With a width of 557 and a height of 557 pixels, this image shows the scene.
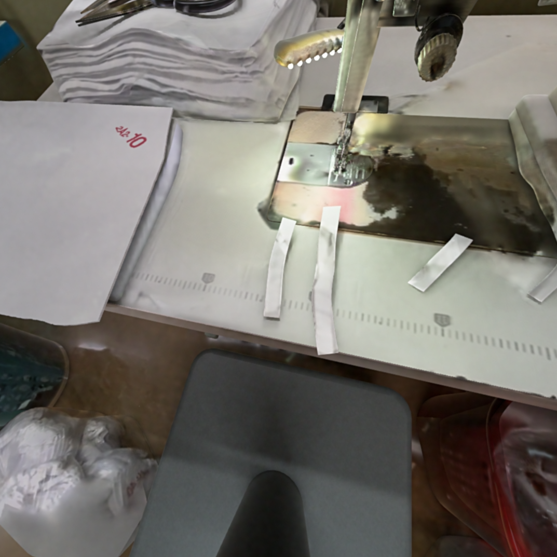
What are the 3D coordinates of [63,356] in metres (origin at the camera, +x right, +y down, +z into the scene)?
(-0.843, 0.307, 0.910)

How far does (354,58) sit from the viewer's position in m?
0.182

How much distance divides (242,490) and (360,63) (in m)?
0.731

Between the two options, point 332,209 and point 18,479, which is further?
point 18,479

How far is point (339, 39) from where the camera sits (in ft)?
0.742

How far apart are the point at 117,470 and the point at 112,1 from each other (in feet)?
3.246

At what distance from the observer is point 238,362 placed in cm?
66.0

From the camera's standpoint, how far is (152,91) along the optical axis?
1.072ft

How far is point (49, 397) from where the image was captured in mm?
830

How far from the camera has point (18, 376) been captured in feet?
2.338

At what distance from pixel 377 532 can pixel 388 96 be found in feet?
2.520

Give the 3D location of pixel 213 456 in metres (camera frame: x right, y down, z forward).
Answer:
(-0.155, 0.421, 0.568)

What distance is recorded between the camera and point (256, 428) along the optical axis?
593 millimetres

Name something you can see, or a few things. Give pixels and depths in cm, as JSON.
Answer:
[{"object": "long loose strip", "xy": [321, 299], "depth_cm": 21.6}]

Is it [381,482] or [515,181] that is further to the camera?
[381,482]

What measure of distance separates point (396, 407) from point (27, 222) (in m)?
0.745

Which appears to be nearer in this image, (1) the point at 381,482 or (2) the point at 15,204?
(2) the point at 15,204

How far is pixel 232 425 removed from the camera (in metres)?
0.596
